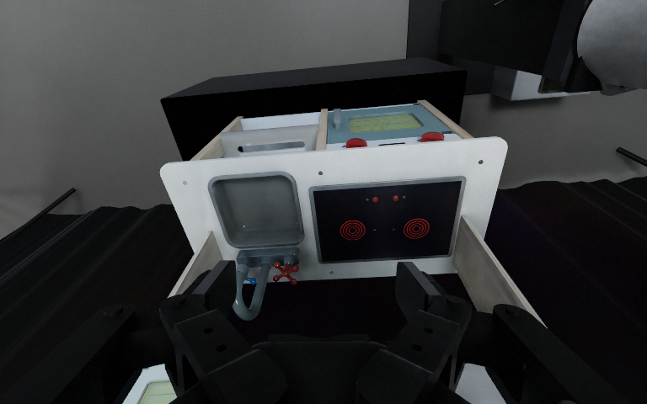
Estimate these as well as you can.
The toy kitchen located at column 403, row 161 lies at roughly 481 mm from the camera.
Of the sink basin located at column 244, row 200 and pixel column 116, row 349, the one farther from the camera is the sink basin located at column 244, row 200.
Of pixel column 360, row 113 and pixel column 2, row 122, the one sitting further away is pixel column 2, row 122.
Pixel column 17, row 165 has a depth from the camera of 1391 mm.
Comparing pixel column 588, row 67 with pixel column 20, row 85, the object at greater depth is pixel column 20, row 85.
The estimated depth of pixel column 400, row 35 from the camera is 1070 mm.
